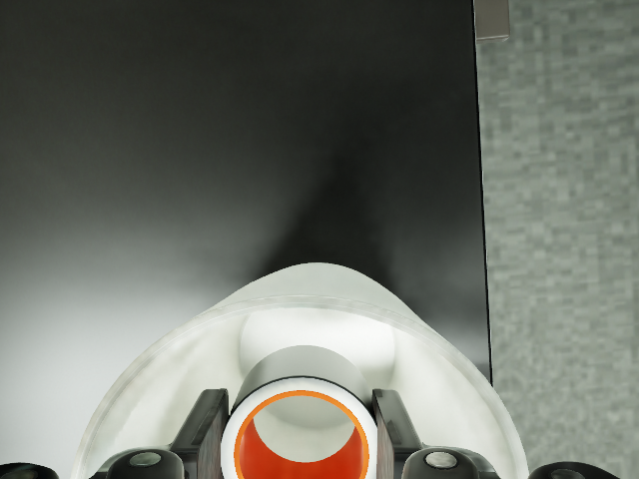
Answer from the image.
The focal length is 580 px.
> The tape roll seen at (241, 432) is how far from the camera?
12.5 cm
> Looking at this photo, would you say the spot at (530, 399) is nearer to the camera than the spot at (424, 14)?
no
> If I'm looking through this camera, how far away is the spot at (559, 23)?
89.9 cm
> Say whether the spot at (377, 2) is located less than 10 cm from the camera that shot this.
no
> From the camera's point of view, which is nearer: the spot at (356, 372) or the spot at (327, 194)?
the spot at (356, 372)
